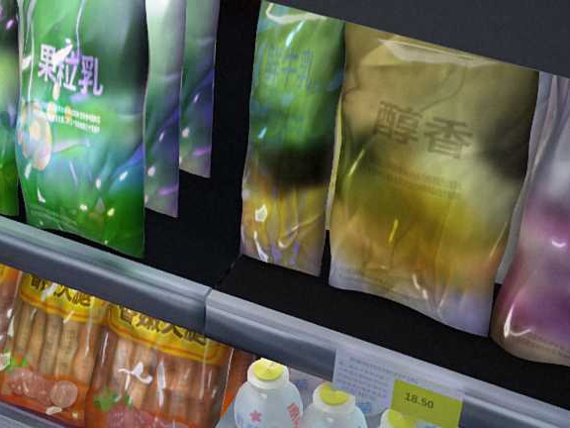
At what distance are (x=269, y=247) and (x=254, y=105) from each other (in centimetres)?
11.3

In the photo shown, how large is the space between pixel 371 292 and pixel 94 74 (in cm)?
24.5

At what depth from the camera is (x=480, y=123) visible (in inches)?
32.08

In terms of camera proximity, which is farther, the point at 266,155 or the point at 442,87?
the point at 266,155

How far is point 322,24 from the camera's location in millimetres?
844

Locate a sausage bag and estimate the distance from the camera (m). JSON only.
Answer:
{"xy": [37, 364], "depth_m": 1.119}

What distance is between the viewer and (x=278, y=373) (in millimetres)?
1051

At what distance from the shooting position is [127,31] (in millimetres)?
860

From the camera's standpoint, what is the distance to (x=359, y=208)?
0.87 metres

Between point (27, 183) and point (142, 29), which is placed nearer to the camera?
point (142, 29)

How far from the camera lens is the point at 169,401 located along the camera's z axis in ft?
3.55

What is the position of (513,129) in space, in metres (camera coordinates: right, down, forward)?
(0.142, -0.053, 0.813)

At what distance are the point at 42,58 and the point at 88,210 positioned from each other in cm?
11.5

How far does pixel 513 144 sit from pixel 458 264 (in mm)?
91

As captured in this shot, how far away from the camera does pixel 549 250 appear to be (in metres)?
0.83

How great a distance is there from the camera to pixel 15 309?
1.13m

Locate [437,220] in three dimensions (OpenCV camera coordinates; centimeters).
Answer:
(9.9, 0.4, 84.7)

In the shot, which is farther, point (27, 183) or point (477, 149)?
point (27, 183)
